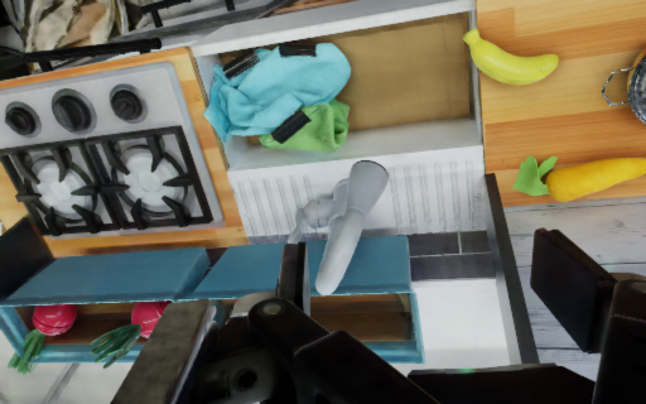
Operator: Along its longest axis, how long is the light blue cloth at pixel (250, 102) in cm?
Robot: Estimated 19.0 cm.
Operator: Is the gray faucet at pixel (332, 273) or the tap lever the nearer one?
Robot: The gray faucet is nearer.
